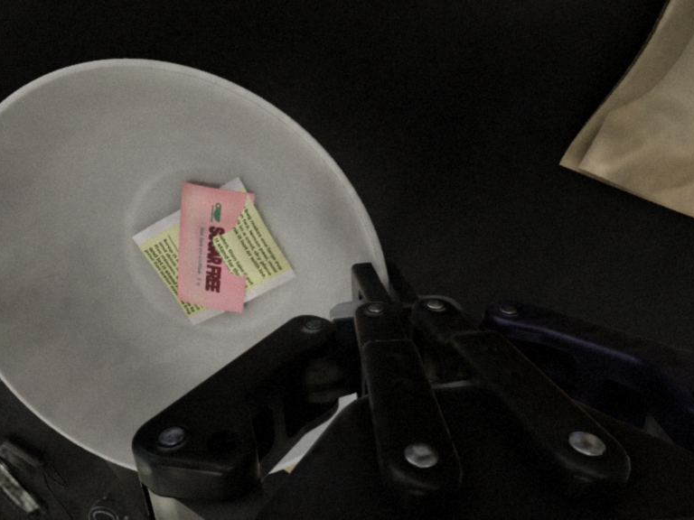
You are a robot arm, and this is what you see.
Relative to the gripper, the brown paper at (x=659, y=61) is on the right.
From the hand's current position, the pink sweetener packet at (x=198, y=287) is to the left.
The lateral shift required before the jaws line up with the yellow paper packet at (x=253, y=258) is 4.9 centimeters left.
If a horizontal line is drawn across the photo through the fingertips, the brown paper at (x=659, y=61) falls above it.
